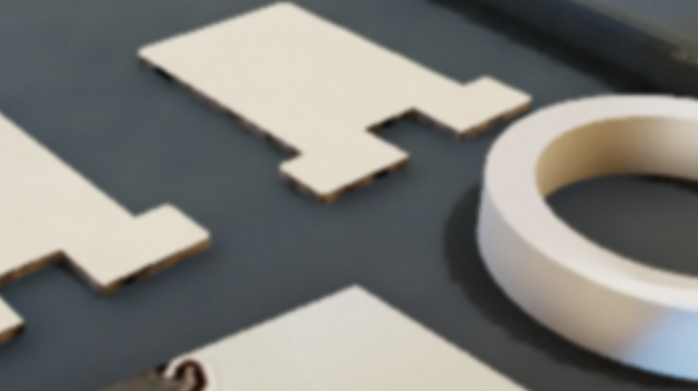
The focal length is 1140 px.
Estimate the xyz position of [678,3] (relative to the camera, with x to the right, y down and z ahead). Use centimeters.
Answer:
(10.5, -6.1, 37.6)

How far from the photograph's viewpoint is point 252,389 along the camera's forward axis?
0.236m

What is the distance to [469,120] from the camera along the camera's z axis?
0.339 metres

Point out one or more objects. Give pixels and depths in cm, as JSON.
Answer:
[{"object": "cream masking tape roll", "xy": [657, 331], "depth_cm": 24.8}]

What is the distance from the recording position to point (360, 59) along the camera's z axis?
0.371m

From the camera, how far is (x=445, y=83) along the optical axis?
359 millimetres

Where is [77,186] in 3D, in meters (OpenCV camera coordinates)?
(-0.072, -0.002, 0.299)

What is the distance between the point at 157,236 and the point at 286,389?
6.5 cm

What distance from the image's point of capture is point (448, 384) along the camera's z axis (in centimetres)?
24.0

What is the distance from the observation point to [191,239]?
0.924ft

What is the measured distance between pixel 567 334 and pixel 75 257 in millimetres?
117

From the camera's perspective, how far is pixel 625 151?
0.320 metres

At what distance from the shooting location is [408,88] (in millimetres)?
355
